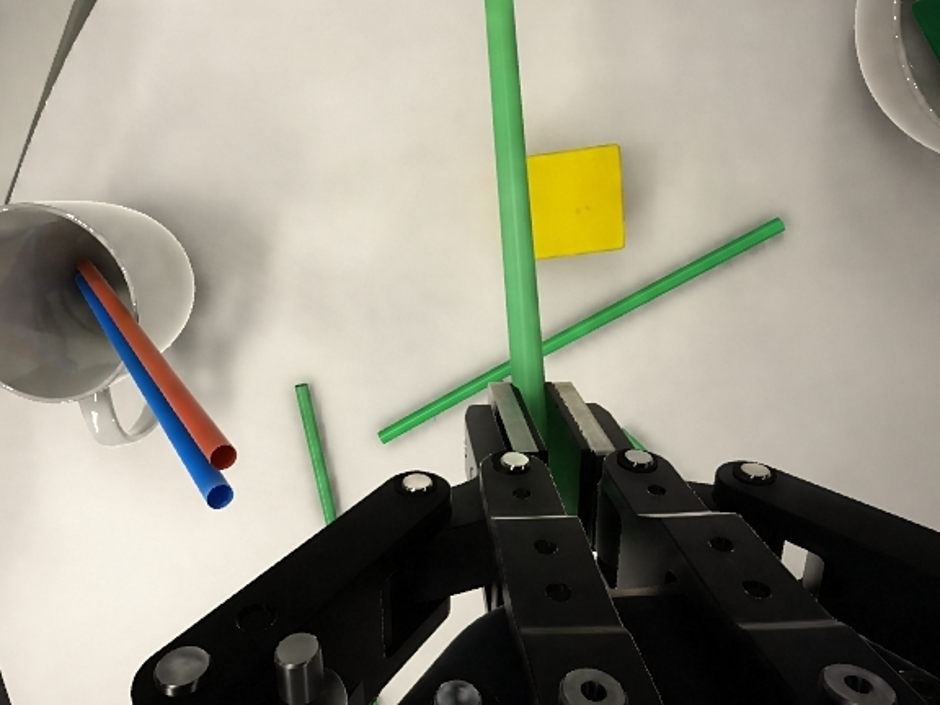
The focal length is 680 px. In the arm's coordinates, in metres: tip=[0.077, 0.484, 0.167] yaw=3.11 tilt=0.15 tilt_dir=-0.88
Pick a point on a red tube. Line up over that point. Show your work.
Red tube: at (193, 408)
Where the gripper would land: (489, 286)
Offset right in the image ≈ -0.102 m
Offset up in the image ≈ -0.010 m
Image right, in the arm's axes = (cos(yaw), sin(yaw)) = (cos(3.11), sin(3.11)) = (-1.000, 0.032)
Image up, in the arm's axes = (-sin(yaw), cos(yaw)) = (-0.032, -1.000)
Move = offset right · image right + offset up · image up = -0.102 · (-1.000, 0.032) + (-0.010) · (-0.032, -1.000) = (0.102, 0.007) m
Goal = tip + move = (0.077, 0.484) + (0.102, 0.007) = (0.179, 0.491) m
Distance to move = √(0.102² + 0.007²) = 0.102 m
Lined up before moving (within 0.02 m)? 0.102 ≥ 0.02, so no
